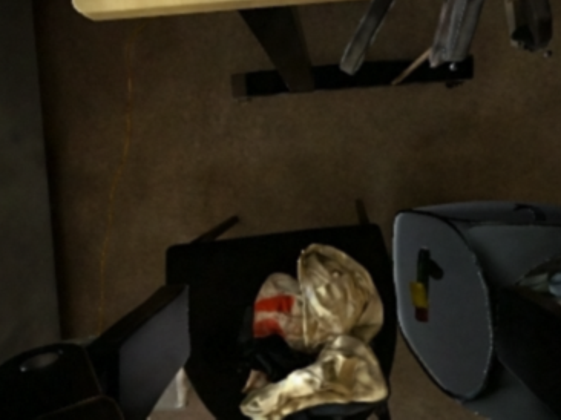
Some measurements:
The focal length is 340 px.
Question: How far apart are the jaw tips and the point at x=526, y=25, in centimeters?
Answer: 39.2 centimeters away.

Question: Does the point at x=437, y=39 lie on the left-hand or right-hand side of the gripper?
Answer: Should be right.

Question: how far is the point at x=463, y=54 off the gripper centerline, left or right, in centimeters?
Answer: Should be 14.9 centimeters to the right.

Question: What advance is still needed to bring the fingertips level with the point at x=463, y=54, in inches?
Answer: I'd say 9.6 inches.

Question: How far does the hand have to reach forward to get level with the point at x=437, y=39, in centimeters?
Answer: 31.1 centimeters forward.

